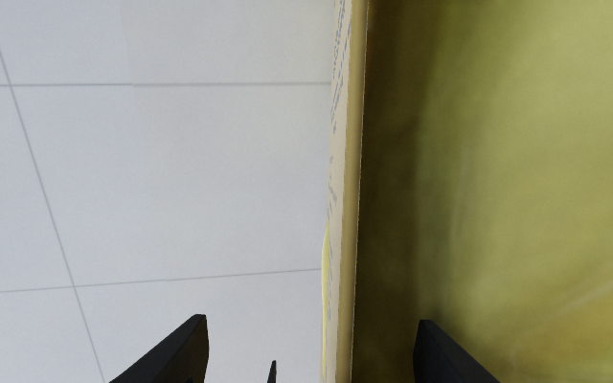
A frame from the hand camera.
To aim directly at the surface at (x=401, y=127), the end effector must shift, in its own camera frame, up.
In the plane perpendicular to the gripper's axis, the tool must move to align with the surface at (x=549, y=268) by 0.061 meters to the right and 0.016 meters up.
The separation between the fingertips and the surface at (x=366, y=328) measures 0.035 meters.
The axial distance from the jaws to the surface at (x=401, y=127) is 0.050 meters.
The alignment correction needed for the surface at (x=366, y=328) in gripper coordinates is 0.018 meters to the right and 0.020 meters down.
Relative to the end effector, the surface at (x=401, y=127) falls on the right.
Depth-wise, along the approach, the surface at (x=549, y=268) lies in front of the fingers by 0.010 meters.
